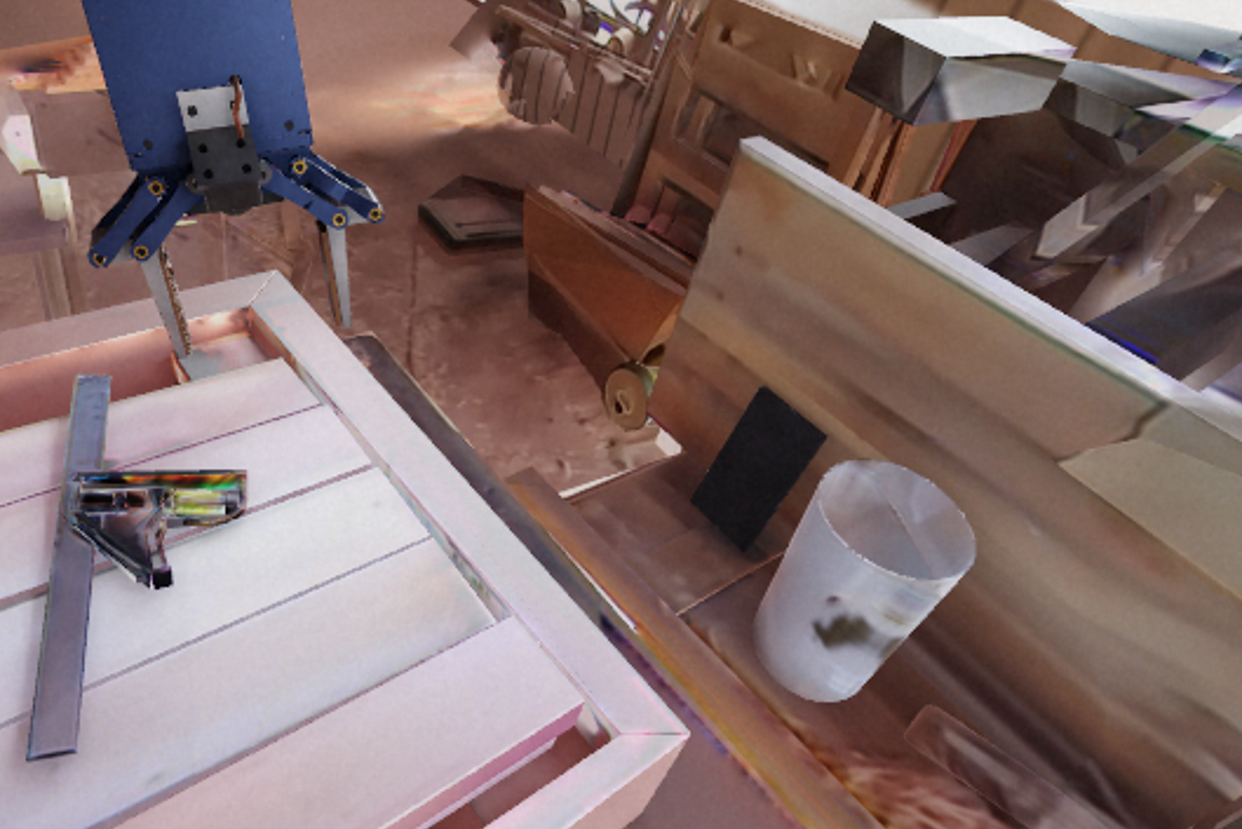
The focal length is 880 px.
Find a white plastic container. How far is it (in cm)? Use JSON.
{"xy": [858, 578], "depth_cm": 67.9}
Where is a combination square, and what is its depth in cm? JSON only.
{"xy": [139, 494], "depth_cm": 56.4}
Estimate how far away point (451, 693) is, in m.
0.49
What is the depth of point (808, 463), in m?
0.84
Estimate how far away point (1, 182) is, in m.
1.83
